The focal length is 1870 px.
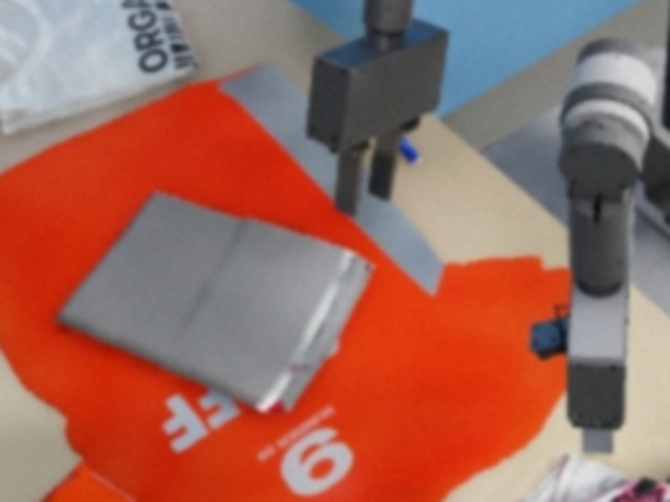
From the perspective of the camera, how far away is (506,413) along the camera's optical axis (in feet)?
5.617

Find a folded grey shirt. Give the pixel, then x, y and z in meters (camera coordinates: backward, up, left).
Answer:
(277, 305), at (-1.782, -0.051, 0.055)

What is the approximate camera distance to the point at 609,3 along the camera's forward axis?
3078mm

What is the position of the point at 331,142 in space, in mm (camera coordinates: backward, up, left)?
(-1728, 100, 4)

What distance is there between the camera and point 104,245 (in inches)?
73.85

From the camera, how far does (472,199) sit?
1.887m

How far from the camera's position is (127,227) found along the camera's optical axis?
1.863 m

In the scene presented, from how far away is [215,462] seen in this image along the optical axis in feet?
5.577

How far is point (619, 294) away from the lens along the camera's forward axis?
4.642ft

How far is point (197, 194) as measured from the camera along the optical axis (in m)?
1.912

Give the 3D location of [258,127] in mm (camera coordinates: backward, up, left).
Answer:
(-1966, 130, 80)
